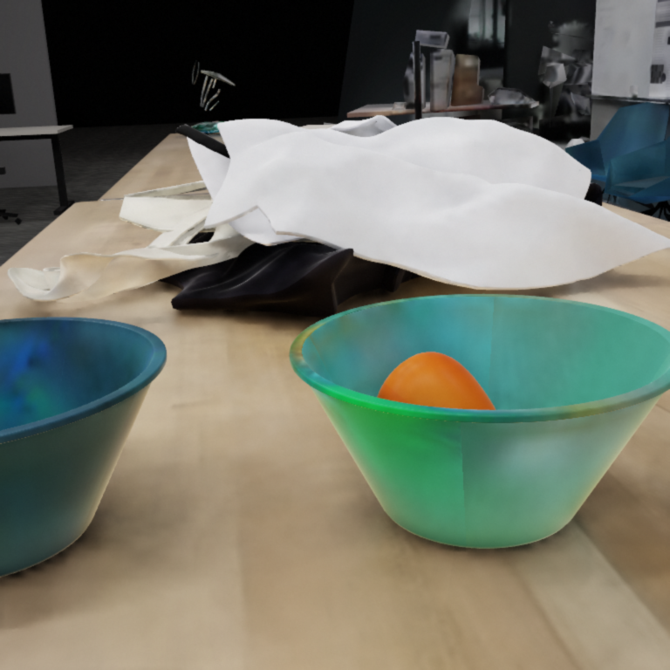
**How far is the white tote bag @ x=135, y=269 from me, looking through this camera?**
51.8 centimetres

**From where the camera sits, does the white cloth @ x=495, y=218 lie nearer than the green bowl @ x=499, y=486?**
no

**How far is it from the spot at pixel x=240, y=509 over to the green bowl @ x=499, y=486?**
9.6 centimetres

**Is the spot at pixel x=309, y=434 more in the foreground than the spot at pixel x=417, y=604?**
no

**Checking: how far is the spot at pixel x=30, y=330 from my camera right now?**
30.9 centimetres

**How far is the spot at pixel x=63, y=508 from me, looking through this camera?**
24.1 centimetres

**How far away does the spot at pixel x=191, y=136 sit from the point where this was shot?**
64.2 centimetres

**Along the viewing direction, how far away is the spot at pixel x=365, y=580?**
23.8 centimetres

